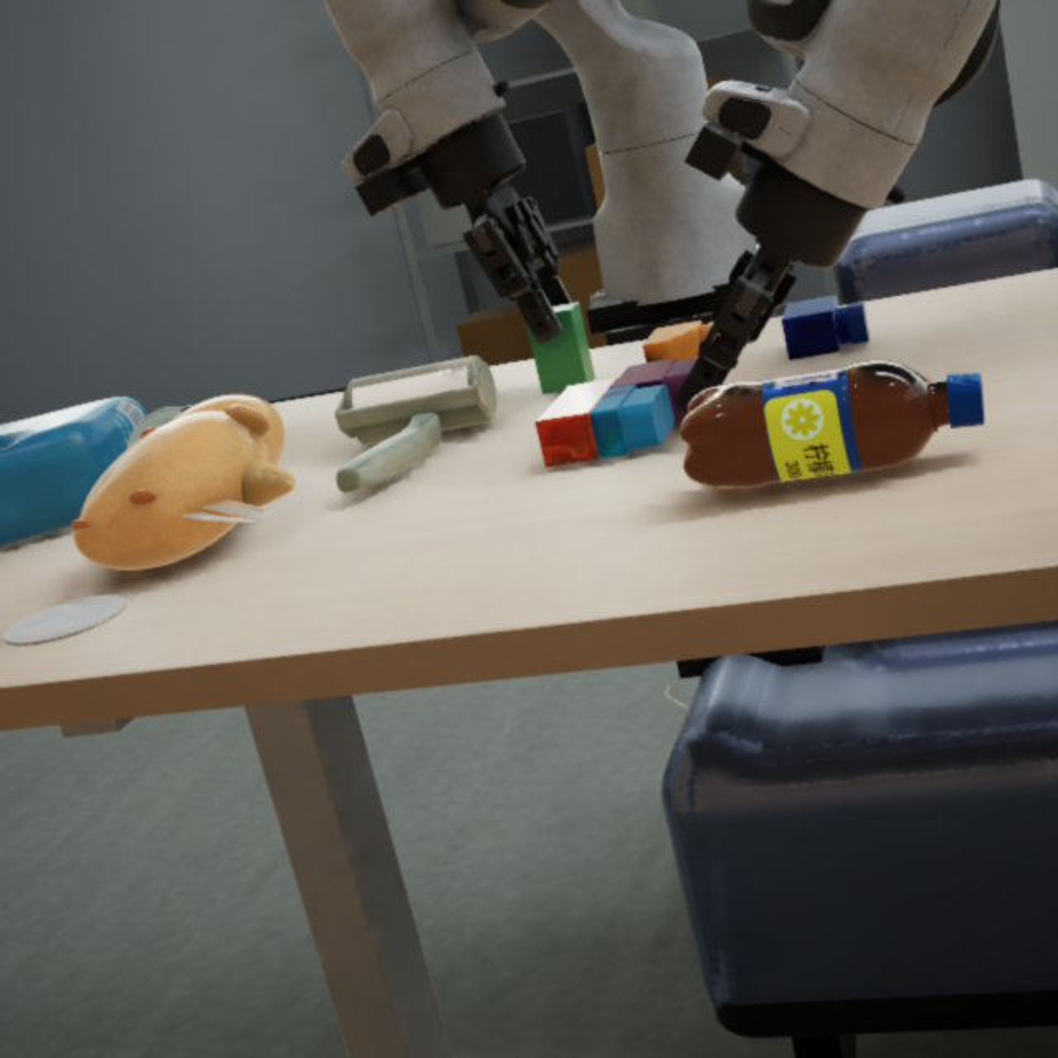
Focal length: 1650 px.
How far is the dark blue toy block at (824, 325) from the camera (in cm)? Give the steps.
Real span ~ 6.0 cm
Endpoints: (783, 332), (866, 318)
Span in the image = sqrt((866 - 783)**2 + (332 - 318)**2) = 84 px
Depth = focal length * real span / span in the image = 1650 * 6.0 / 84 = 117.9 cm
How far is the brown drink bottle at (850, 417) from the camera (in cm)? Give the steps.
Real span ~ 14.2 cm
Endpoints: (684, 442), (948, 404)
Span in the image = sqrt((948 - 684)**2 + (442 - 404)**2) = 267 px
Depth = focal length * real span / span in the image = 1650 * 14.2 / 267 = 87.8 cm
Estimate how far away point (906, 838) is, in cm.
139.8
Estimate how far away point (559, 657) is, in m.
0.790
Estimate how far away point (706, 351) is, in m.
1.060
